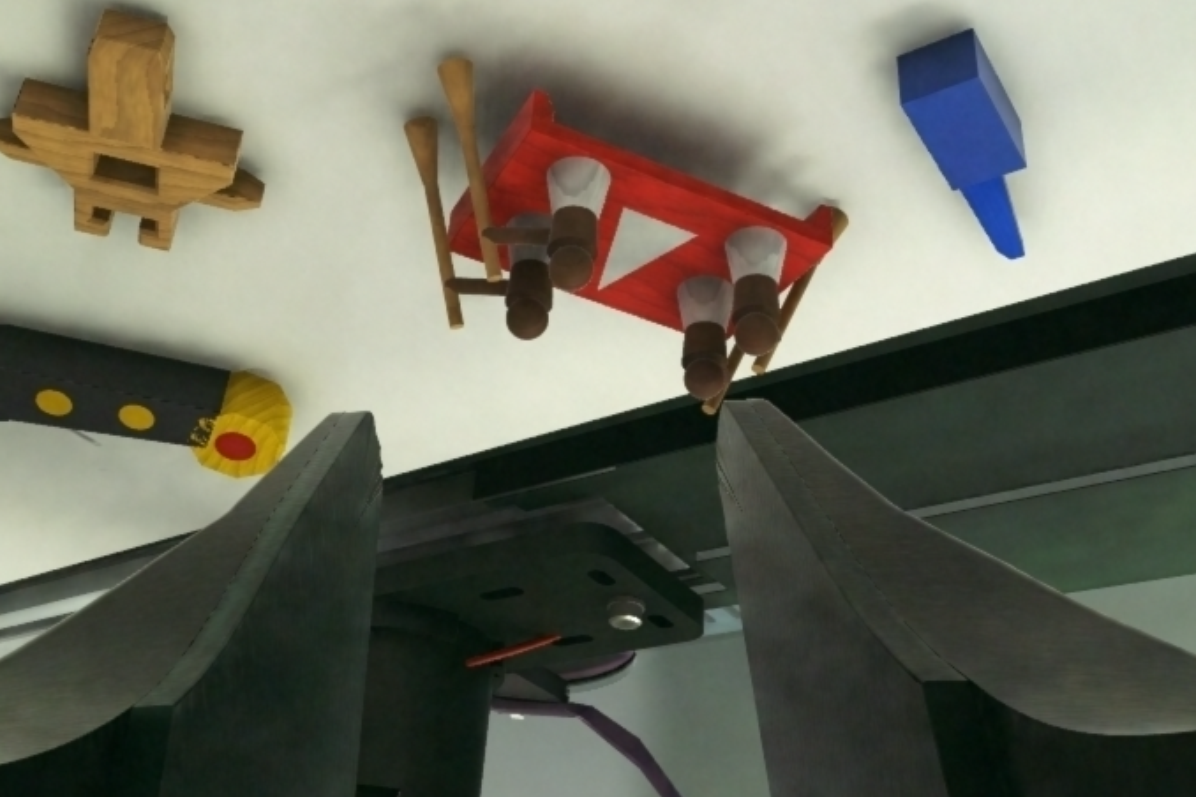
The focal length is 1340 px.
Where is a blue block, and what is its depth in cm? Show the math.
Pixel: (972, 106)
Edge pixels: (938, 167), (1021, 125)
Apparent size = sqrt((1021 - 938)**2 + (167 - 125)**2) = 93 px
Physical size ~ 1.8 cm
Distance from the camera = focal length * physical size / apparent size = 1340 * 1.8 / 93 = 25.9 cm
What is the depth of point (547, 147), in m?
0.238
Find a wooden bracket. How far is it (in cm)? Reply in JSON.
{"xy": [120, 164], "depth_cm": 28.1}
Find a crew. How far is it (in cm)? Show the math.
Pixel: (517, 219)
Edge pixels: (421, 179), (787, 326)
Apparent size = sqrt((787 - 421)**2 + (326 - 179)**2) = 394 px
Physical size ~ 7.6 cm
Distance from the camera = focal length * physical size / apparent size = 1340 * 7.6 / 394 = 25.8 cm
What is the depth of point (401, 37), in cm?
25.1
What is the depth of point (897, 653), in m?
0.080
